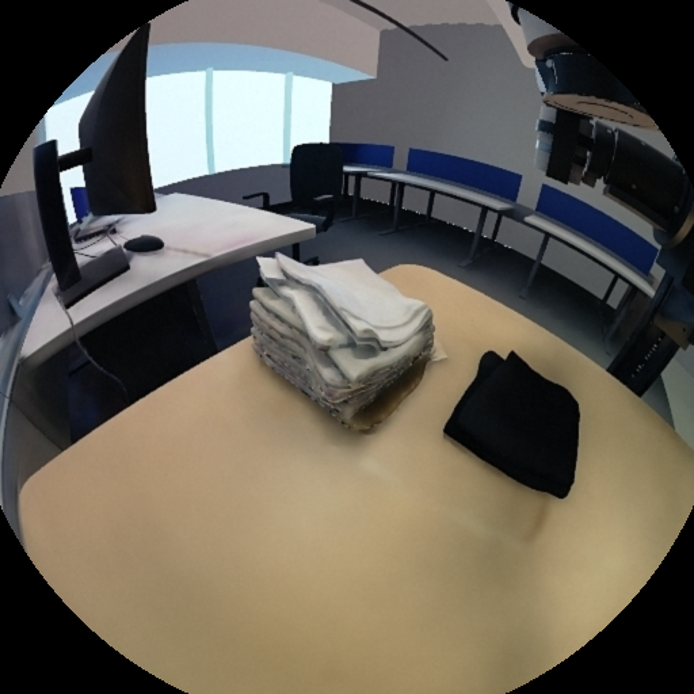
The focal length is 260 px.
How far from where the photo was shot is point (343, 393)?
0.23 m

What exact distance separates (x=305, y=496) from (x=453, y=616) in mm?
177

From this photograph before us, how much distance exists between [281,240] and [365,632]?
0.66 m

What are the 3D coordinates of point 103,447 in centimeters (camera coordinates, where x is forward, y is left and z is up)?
(20.3, 29.3, -12.2)

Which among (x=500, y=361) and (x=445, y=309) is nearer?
(x=500, y=361)

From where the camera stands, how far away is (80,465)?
176mm

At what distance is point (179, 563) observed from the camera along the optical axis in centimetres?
14.1

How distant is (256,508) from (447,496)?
0.18 m

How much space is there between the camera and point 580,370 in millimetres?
349

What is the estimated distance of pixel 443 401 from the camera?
11.73 inches

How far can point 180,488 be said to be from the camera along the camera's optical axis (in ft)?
0.64

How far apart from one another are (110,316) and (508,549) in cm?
66.5

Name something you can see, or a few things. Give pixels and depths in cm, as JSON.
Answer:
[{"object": "monitor", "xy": [106, 182], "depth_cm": 30.0}, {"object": "computer mouse", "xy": [148, 246], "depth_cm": 47.8}, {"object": "folded black towel", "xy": [519, 476], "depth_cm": 21.2}, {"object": "white towel", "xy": [380, 327], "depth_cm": 25.2}]

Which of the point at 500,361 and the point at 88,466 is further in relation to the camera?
the point at 500,361

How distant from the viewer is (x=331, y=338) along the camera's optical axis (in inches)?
8.30

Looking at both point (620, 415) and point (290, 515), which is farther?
point (620, 415)

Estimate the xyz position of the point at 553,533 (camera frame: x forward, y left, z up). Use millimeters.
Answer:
(165, -218, -197)

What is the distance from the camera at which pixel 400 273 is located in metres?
0.54
